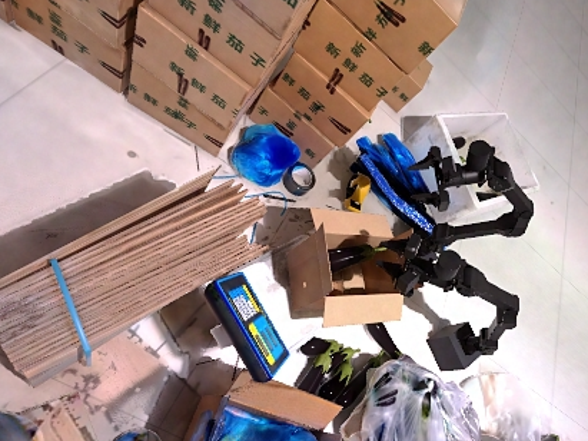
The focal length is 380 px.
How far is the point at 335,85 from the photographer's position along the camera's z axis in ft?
4.027

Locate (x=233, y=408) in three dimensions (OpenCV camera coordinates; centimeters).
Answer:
(-14.4, 46.6, 92.0)

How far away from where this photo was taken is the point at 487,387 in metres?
1.451

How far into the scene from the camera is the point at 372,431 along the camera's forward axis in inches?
41.51

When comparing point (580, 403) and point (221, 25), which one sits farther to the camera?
point (580, 403)

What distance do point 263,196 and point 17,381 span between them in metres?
0.837

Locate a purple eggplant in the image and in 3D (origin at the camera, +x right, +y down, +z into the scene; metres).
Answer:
(312, 384), at (0.062, 0.508, 1.132)

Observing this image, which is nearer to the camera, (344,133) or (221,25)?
(221,25)

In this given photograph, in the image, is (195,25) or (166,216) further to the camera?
(195,25)

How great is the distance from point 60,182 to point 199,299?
0.482 m

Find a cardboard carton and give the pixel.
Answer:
[225, 105]

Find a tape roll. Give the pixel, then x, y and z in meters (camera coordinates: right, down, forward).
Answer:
(299, 191), at (0.031, -0.102, 1.427)

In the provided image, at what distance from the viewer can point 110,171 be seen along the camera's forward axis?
3.970 ft

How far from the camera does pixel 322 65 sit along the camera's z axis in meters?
1.202

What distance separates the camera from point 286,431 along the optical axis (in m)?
0.919

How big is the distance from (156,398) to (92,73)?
97.7 centimetres

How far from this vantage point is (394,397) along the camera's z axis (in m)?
1.084

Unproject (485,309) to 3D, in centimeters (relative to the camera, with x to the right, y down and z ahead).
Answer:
(91.9, 42.5, 168.5)

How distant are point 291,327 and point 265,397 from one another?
283mm

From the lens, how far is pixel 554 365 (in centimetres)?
175.8
